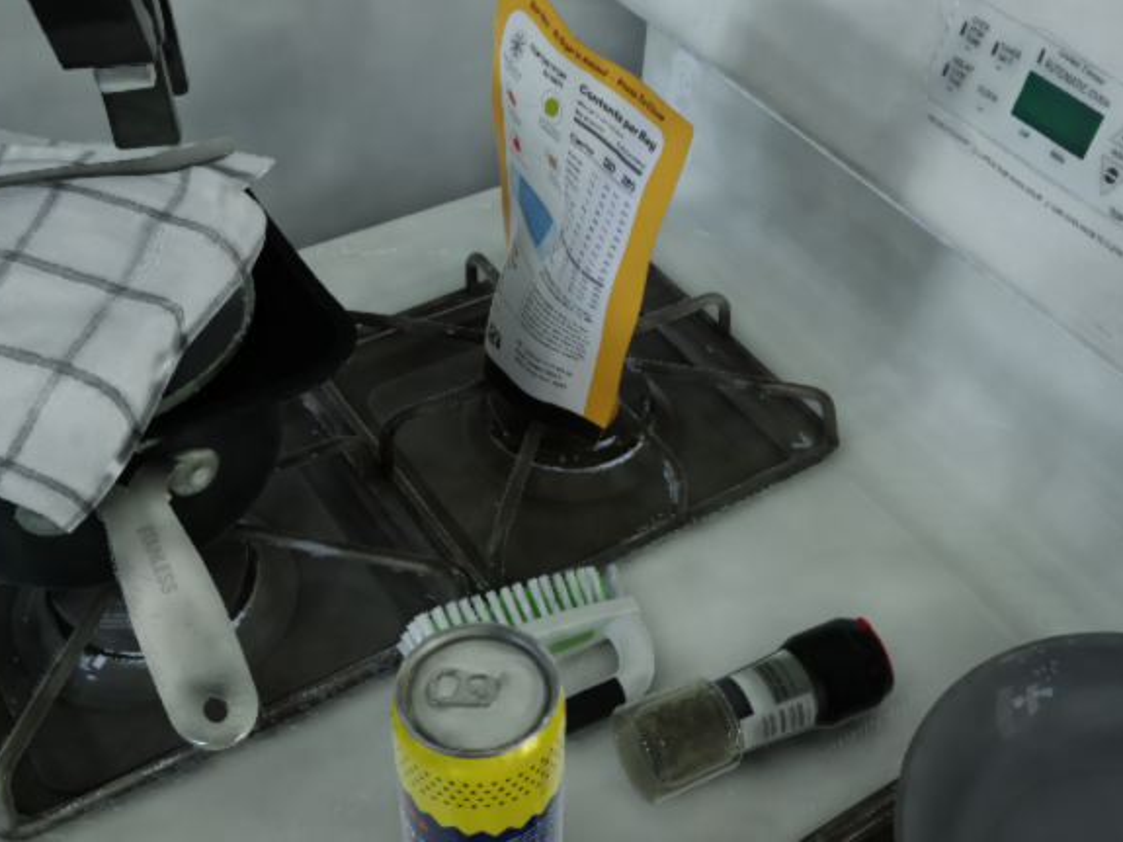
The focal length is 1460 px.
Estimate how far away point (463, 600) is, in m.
0.629
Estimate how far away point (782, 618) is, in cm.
69.1
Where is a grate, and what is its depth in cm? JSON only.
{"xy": [807, 413], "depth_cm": 78.7}
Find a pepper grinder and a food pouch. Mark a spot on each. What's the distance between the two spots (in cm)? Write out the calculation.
Pepper grinder: at (795, 698), depth ≈ 61.4 cm
Food pouch: at (549, 360), depth ≈ 69.5 cm
Difference across the image ≈ 18.3 cm
Depth difference = 69.5 − 61.4 = 8.1 cm
Distance = √(difference across the image² + depth difference²) = √(18.3² + 8.1²) = 20.0 cm
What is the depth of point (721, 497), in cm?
73.4
